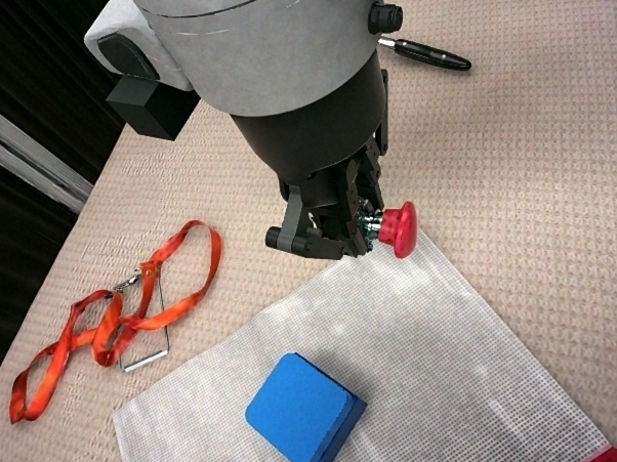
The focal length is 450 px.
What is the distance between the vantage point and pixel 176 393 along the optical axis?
0.419m

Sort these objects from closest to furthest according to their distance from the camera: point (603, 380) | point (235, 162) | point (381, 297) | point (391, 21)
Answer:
point (391, 21) → point (603, 380) → point (381, 297) → point (235, 162)

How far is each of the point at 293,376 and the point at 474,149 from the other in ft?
0.943

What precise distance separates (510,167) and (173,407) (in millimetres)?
391

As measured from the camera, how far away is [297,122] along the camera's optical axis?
184 mm

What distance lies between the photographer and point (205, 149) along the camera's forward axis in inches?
22.44

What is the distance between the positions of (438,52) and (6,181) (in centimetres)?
53.6

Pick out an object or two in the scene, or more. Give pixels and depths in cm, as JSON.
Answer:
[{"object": "orange lanyard", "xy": [145, 324], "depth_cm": 45.0}, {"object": "blue box", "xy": [295, 395], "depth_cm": 32.5}]

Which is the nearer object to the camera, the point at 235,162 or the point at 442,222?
the point at 442,222

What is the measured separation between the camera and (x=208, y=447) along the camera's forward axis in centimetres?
38.8

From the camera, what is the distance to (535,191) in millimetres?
409

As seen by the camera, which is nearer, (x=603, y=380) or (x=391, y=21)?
(x=391, y=21)

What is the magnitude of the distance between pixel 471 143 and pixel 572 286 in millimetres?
170

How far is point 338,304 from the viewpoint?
412 mm

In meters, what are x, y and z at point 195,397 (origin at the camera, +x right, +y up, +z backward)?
(-0.104, -0.154, -0.412)

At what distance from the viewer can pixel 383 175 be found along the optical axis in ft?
1.535

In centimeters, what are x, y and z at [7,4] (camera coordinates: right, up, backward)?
(-41.8, 31.5, -62.8)

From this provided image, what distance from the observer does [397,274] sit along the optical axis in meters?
0.408
